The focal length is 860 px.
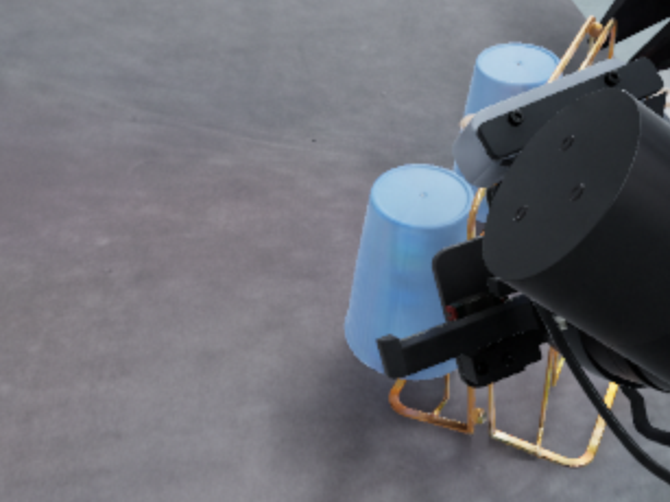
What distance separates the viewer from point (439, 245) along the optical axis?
0.451 meters

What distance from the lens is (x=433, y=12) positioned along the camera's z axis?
3.178ft

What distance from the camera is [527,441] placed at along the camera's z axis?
51.3 centimetres

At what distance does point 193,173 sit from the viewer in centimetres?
75.5

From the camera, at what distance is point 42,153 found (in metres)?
0.796

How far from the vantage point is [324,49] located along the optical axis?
36.12 inches

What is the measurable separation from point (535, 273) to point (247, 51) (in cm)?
75.2

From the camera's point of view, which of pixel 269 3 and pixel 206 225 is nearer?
pixel 206 225

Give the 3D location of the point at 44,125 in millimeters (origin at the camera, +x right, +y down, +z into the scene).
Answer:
(-279, -121, 835)

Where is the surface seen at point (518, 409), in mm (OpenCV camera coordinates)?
(114, 98, 532)

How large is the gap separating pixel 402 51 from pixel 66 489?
57.2 cm

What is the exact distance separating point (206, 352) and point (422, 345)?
0.957 ft

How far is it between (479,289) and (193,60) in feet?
2.103

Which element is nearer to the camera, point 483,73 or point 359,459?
point 359,459

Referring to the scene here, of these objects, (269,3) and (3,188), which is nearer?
(3,188)

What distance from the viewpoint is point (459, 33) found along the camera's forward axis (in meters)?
0.924

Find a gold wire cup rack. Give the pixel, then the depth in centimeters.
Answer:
[509, 441], 50.7 centimeters

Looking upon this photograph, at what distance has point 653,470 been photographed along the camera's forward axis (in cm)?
23.9
